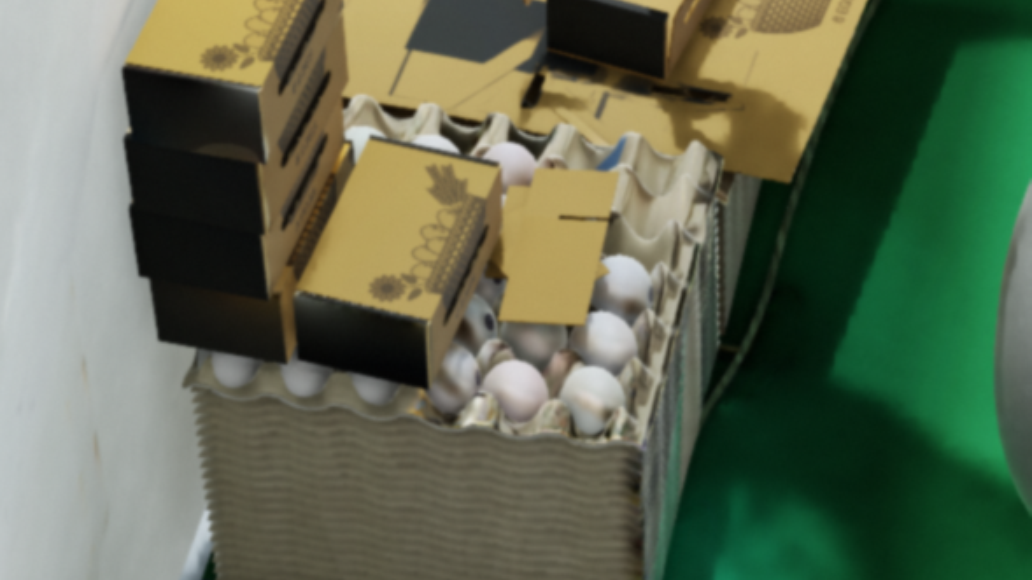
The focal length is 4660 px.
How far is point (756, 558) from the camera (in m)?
3.154
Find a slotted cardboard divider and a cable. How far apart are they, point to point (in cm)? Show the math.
Slotted cardboard divider: at (573, 249), depth: about 304.2 cm
Cable: at (780, 237), depth: about 336.1 cm
Gap across the image: about 17.9 cm
Depth gap = 336.1 - 304.2 = 31.9 cm
Straight-line distance = sqrt(gap across the image^2 + depth gap^2) = sqrt(17.9^2 + 31.9^2) = 36.6 cm
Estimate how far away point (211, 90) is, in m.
2.846
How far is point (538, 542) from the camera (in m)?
3.057
